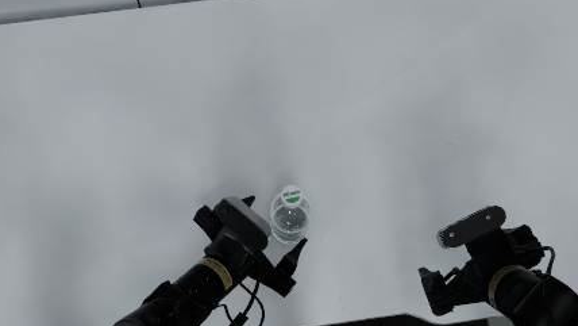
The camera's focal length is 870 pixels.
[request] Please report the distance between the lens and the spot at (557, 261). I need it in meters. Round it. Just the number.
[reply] 1.4
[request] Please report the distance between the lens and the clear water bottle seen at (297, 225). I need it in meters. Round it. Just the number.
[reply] 1.3
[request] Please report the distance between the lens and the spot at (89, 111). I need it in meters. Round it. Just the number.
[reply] 1.4
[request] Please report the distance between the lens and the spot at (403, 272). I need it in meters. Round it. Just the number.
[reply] 1.3
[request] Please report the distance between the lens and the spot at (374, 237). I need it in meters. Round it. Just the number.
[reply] 1.4
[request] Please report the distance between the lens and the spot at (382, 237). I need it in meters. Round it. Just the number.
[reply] 1.4
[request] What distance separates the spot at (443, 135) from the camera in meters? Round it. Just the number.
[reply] 1.4
